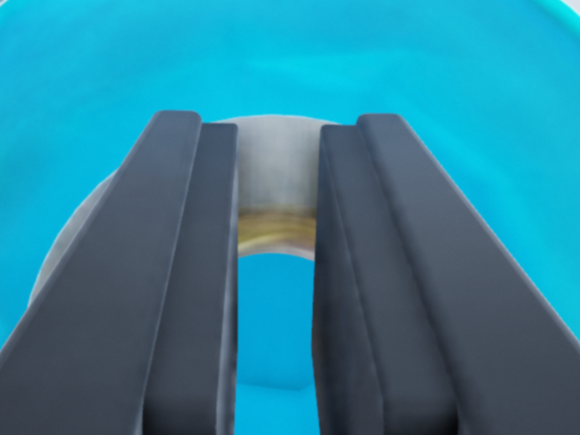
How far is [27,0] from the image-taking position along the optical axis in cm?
6.9

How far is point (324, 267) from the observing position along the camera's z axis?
2.57 inches

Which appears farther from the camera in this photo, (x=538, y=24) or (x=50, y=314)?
(x=538, y=24)

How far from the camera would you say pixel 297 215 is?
8.0cm

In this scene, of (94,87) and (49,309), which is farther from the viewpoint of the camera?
(94,87)

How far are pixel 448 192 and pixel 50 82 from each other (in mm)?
46

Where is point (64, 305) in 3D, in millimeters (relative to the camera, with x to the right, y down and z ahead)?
(-11, 4, 40)

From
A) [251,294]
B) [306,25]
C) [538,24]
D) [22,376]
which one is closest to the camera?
[22,376]

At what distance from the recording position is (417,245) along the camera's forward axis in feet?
0.157

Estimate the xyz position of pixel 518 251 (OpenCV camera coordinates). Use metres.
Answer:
(0.028, 0.004, 0.105)

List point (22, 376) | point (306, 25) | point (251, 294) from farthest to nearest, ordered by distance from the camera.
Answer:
point (251, 294) > point (306, 25) > point (22, 376)

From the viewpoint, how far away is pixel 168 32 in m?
0.089

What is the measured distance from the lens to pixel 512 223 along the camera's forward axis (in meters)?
0.105

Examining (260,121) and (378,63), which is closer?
(260,121)

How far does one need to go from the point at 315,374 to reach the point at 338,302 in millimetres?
21

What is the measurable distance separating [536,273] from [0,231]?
0.061m

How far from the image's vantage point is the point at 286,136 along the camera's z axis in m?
0.081

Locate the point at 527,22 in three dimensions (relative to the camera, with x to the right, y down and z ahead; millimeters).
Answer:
(20, -17, 74)

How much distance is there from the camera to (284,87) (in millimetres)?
119

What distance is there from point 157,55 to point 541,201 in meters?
0.046

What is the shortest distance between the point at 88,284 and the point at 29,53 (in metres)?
0.041

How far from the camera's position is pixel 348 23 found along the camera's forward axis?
3.59 inches
